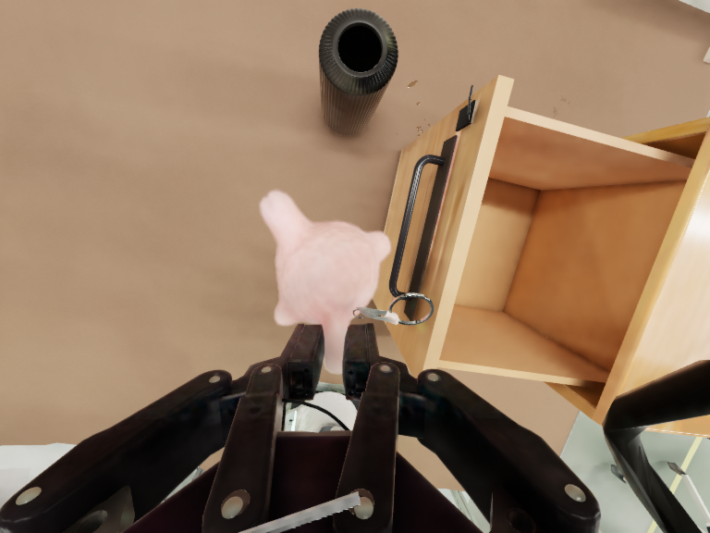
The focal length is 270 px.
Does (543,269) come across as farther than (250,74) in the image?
Yes

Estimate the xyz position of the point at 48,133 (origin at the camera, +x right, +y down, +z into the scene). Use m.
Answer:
(-0.532, -0.230, 0.471)

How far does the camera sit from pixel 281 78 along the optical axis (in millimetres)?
491

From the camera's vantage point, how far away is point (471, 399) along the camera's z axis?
0.09 meters

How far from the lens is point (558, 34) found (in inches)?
20.71

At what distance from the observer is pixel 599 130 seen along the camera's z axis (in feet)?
1.88

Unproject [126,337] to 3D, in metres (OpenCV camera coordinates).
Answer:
(-0.469, 0.145, 0.556)

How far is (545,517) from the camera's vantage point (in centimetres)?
6.1

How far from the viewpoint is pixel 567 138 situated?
0.965 feet

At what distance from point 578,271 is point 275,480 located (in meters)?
0.56

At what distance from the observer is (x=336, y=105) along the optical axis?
385 millimetres

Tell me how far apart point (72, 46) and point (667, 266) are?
879 mm

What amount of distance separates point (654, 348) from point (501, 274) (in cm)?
32.4

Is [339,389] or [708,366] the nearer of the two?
[708,366]

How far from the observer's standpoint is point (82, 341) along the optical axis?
1.800 ft

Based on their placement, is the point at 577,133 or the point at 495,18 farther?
the point at 495,18
